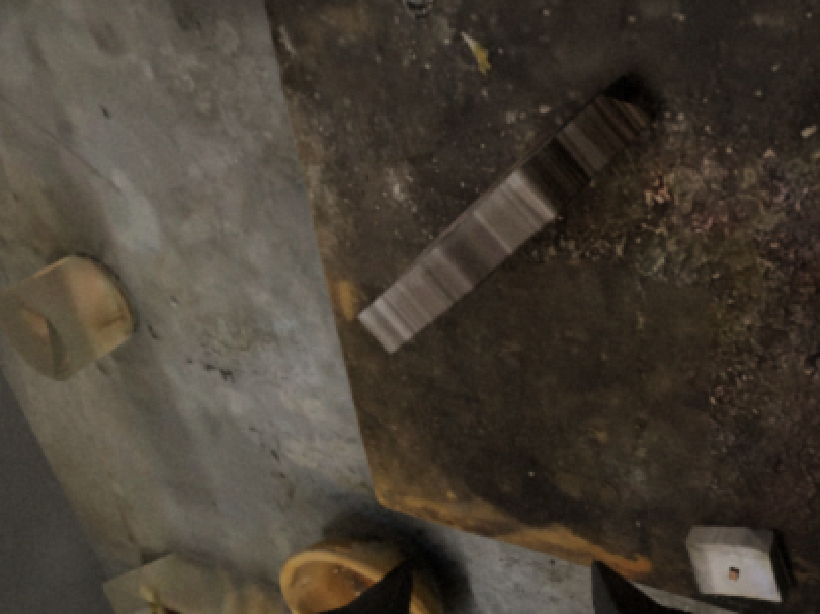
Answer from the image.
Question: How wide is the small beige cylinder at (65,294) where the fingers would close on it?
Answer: Around 7 cm

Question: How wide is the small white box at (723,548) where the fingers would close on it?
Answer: Around 3 cm

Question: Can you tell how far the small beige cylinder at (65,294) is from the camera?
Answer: Around 41 cm

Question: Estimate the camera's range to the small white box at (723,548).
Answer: Around 28 cm

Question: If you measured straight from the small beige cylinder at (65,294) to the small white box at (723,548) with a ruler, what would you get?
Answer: Around 33 cm

